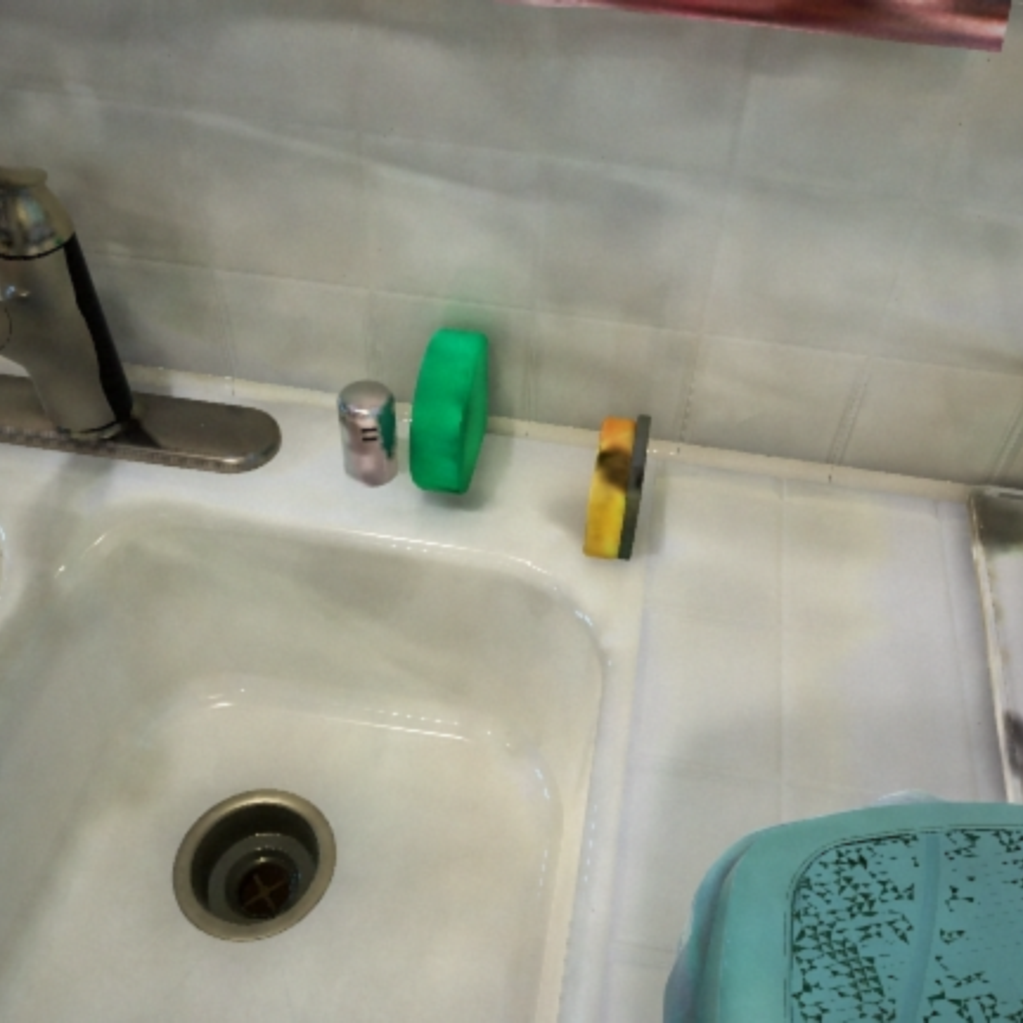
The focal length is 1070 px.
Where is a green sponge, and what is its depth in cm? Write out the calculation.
Pixel: (458, 382)
Opposite edges: (438, 491), (462, 329)
Size in the image = √((462 − 438)² + (491 − 329)²) = 164 px
True size ≈ 10.9 cm
Depth = focal length × true size ÷ size in the image = 1070 × 10.9 ÷ 164 = 71.1 cm
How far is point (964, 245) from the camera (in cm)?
63.5
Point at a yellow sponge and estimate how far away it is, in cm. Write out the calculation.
Pixel: (623, 472)
Opposite edges: (604, 558), (628, 419)
Size in the image = √((628 − 604)² + (558 − 419)²) = 141 px
True size ≈ 9.4 cm
Depth = focal length × true size ÷ size in the image = 1070 × 9.4 ÷ 141 = 71.3 cm
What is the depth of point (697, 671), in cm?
65.7
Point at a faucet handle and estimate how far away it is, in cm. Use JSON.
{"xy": [8, 204], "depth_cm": 62.2}
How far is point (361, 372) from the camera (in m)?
0.776
